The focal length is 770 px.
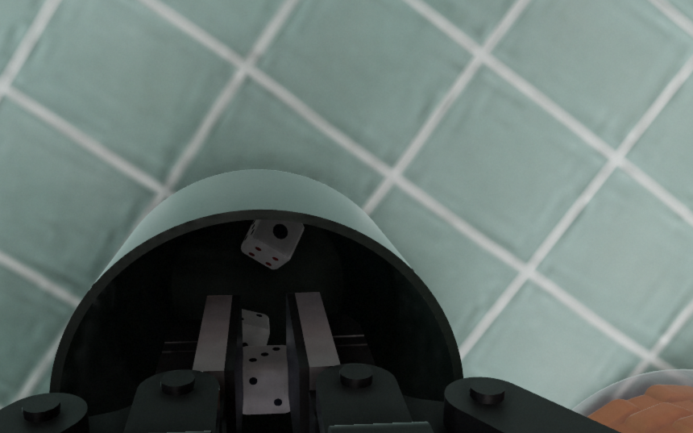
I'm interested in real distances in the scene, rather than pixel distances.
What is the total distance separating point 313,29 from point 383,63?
0.020 metres

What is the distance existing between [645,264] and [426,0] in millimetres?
97

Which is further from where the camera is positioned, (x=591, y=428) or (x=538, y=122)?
(x=538, y=122)

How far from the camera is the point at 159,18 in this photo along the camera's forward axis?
187 mm

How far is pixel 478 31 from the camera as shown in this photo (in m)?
0.198

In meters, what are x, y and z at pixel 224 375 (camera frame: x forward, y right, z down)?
(0.120, -0.019, 0.025)

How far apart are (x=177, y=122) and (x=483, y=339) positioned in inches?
4.10

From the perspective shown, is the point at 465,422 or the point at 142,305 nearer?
the point at 465,422

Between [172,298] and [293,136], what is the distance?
0.177 feet

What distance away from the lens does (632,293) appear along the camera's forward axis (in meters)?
0.222

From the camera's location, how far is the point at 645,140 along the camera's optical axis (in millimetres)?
211

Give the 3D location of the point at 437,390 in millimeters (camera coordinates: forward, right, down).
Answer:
(157, 18, 35)

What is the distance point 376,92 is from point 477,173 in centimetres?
3.5

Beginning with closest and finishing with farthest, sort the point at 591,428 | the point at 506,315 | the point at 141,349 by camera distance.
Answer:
1. the point at 591,428
2. the point at 141,349
3. the point at 506,315

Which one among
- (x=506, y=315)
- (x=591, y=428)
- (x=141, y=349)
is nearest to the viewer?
(x=591, y=428)

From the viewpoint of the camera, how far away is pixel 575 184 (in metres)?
0.212

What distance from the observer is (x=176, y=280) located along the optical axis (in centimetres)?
20.2

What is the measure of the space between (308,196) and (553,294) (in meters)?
0.098

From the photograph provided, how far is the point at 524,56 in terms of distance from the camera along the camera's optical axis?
201 mm

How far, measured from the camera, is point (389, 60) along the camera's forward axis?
197 mm

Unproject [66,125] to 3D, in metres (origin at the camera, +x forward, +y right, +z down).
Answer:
(0.191, -0.071, -0.023)

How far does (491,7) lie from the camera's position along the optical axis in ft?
0.646
